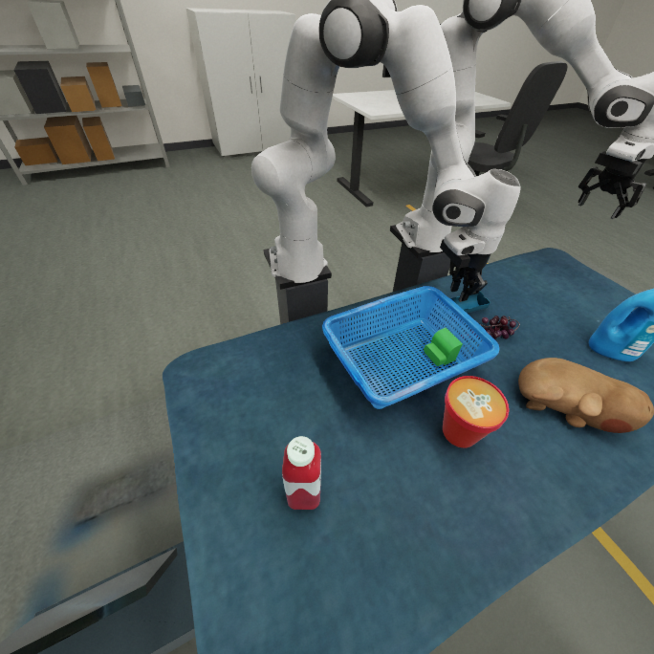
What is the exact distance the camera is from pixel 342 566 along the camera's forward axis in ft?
1.88

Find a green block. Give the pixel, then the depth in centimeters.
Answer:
[447,345], 82.5 centimeters

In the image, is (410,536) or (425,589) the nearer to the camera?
(425,589)

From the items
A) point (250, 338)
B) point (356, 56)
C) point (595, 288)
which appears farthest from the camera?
point (595, 288)

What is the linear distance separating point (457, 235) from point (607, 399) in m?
0.47

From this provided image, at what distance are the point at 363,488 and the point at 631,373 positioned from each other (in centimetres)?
75.8

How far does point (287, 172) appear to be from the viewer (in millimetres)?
798

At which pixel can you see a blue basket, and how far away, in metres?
[380,401], 0.670 metres

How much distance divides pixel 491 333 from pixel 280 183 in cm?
68.1

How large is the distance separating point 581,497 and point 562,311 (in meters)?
0.57

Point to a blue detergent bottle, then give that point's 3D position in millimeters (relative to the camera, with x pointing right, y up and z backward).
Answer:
(621, 331), at (741, -10, -832)

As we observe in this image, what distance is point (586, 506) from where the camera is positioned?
63.4cm

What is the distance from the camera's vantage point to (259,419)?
75.5 cm

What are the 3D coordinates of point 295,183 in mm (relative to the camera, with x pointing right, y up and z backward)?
(-75, 352, -830)

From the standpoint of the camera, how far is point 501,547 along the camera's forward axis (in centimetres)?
58.9

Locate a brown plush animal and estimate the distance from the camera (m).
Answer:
(535,379), 0.753 m

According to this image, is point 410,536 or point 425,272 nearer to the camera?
point 410,536

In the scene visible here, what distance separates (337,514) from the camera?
62.5 cm

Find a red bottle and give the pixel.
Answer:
(308, 484)

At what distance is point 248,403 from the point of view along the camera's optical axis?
781mm

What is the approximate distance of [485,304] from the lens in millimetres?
975

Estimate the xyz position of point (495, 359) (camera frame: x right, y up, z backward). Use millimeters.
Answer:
(440, -83, -878)
